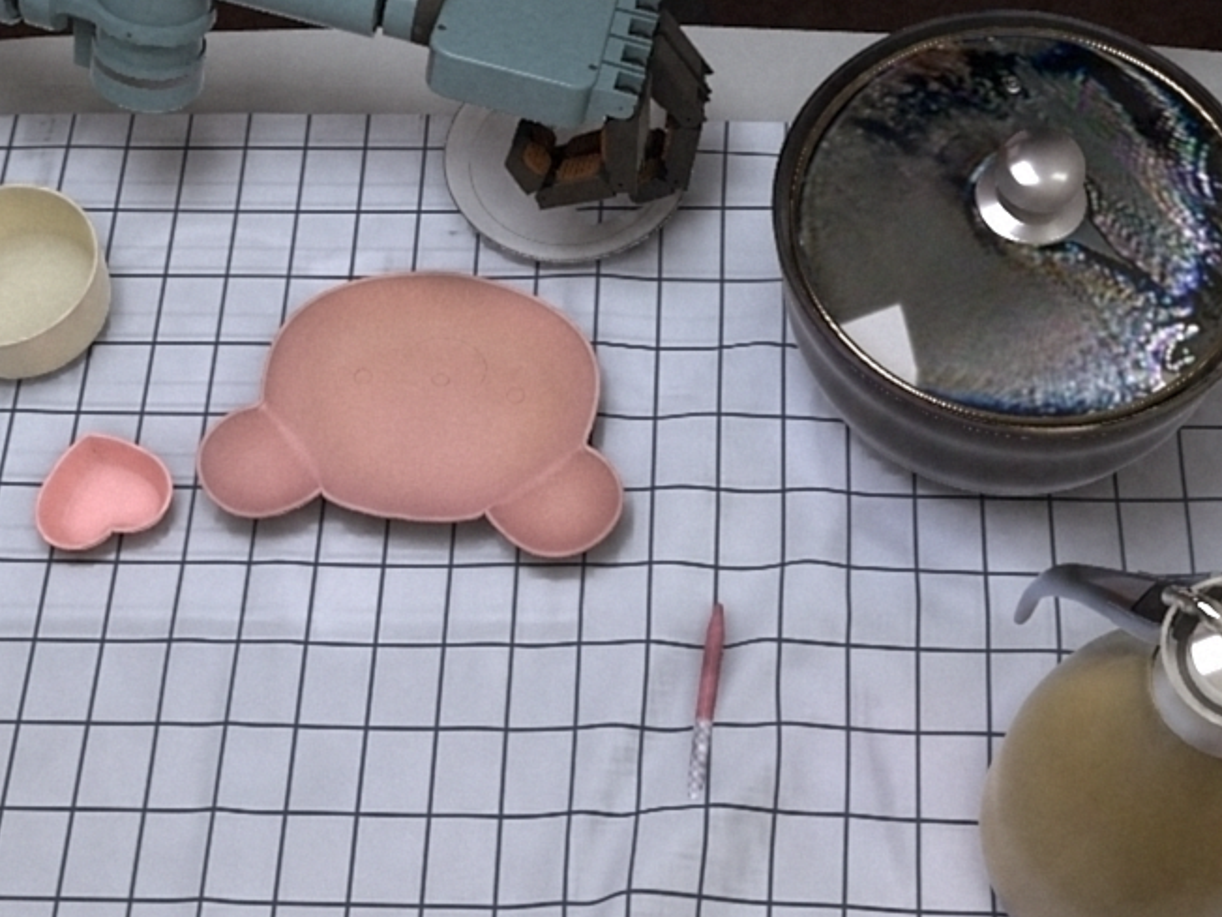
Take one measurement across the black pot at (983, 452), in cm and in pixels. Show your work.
Actual size ≈ 23.2 cm
Edge pixels: (1115, 470), (1172, 62)
Size in the image = sqrt((1172 - 1115)^2 + (470 - 62)^2) = 412 px
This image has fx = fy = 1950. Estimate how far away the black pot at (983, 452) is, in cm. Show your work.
Distance = focal length * actual size / size in the image = 1950 * 23.2 / 412 = 109.8 cm
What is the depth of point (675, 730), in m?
1.027
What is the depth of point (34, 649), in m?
1.059
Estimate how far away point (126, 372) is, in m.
1.142
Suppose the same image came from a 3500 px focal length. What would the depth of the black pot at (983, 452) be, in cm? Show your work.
Distance = focal length * actual size / size in the image = 3500 * 23.2 / 412 = 197.1 cm
